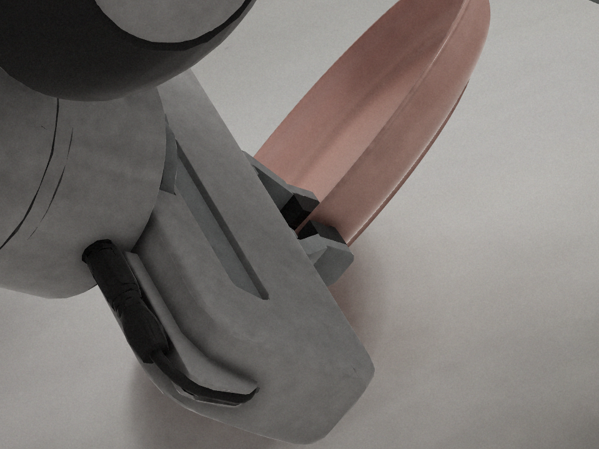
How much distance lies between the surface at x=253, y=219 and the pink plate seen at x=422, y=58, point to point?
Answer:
The segment joining the surface at x=253, y=219 and the pink plate seen at x=422, y=58 has a length of 219 mm.
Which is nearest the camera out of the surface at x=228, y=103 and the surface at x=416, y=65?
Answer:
Between the surface at x=416, y=65 and the surface at x=228, y=103, the nearer to the camera turns out to be the surface at x=416, y=65.
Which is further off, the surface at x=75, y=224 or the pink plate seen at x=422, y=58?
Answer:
Between the surface at x=75, y=224 and the pink plate seen at x=422, y=58, the more distant from the lens is the pink plate seen at x=422, y=58.
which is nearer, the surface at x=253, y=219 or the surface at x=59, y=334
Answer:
Between the surface at x=253, y=219 and the surface at x=59, y=334, the one closer to the camera is the surface at x=253, y=219.
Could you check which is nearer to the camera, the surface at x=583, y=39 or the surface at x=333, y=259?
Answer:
Measured from the camera, the closer of the surface at x=583, y=39 and the surface at x=333, y=259 is the surface at x=333, y=259.
